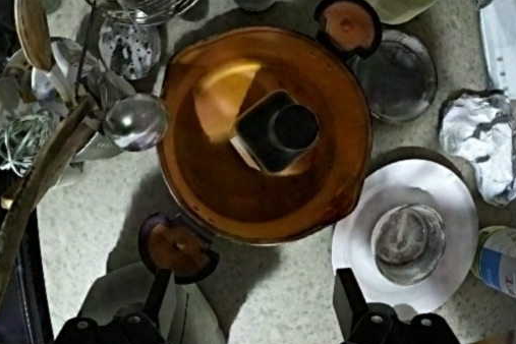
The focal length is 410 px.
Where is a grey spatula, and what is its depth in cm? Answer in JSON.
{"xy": [7, 94], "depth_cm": 34.1}
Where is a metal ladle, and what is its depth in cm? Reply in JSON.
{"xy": [131, 123], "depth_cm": 31.7}
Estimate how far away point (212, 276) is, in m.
0.521
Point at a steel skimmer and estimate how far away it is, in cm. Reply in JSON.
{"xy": [115, 62], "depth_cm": 33.6}
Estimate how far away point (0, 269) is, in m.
0.181
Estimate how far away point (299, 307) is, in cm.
52.9
